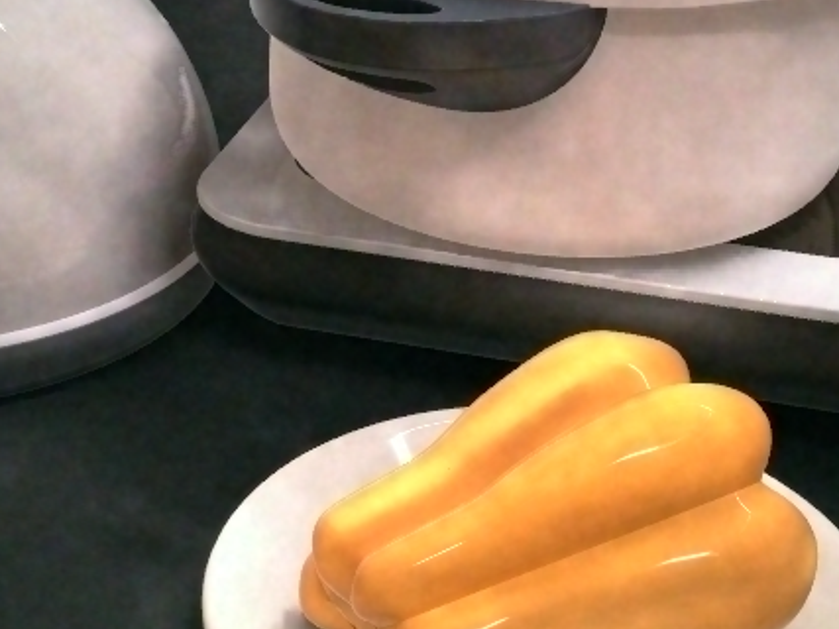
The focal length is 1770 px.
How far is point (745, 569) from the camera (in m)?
0.223
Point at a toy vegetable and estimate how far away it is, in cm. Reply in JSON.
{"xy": [447, 574], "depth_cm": 22.6}
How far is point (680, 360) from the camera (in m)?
0.242
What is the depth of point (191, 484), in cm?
29.6
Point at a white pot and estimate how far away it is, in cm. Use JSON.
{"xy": [533, 73], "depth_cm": 26.5}
